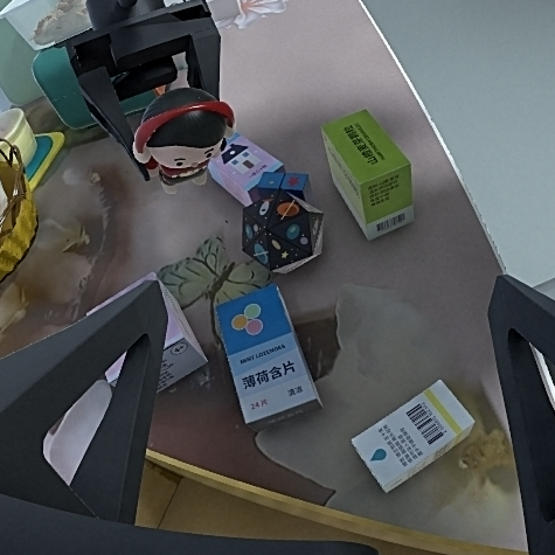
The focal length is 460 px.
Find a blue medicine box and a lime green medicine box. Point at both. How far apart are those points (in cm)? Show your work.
Blue medicine box: pixel (255, 356), depth ≈ 31.3 cm
Lime green medicine box: pixel (386, 202), depth ≈ 35.9 cm
Gap in the image plane ≈ 14.7 cm
Depth gap = 35.9 − 31.3 = 4.6 cm
Distance = √(gap in the image plane² + depth gap²) = √(14.7² + 4.6²) = 15.4 cm
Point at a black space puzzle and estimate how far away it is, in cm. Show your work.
Location: (269, 235)
Opposite edges: (243, 220), (323, 225)
Size in pixels = √((323 − 243)² + (225 − 220)²) = 80 px
Real size ≈ 6.4 cm
Depth = focal length × real size ÷ size in pixels = 460 × 6.4 ÷ 80 = 36.8 cm
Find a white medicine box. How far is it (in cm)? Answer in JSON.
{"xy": [408, 424], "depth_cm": 25.0}
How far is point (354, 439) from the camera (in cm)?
25.1
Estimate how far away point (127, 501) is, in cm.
8.7
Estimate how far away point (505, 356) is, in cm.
10.5
